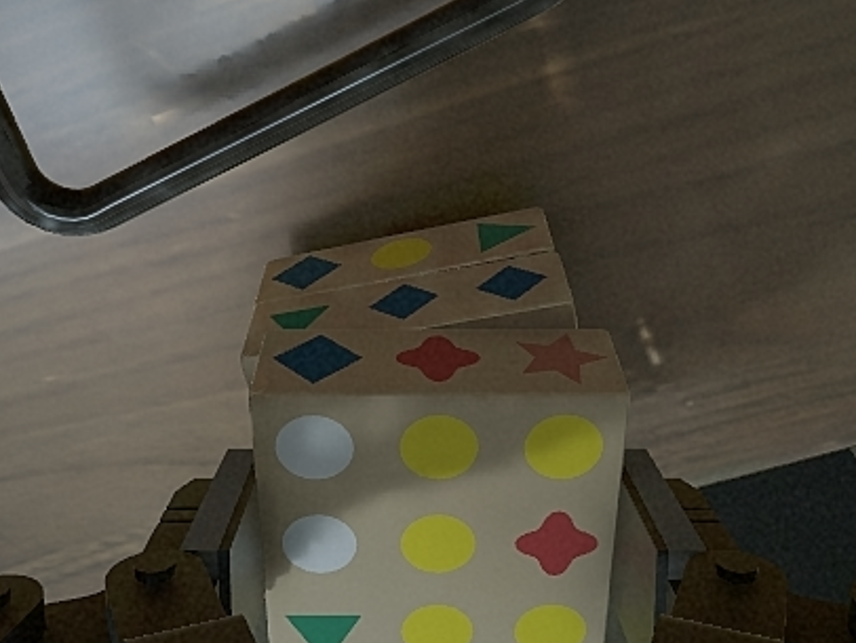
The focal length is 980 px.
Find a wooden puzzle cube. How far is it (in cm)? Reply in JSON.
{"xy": [458, 365], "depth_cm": 15.0}
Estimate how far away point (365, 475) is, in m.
0.149
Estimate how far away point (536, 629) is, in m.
0.162
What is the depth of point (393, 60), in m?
0.147
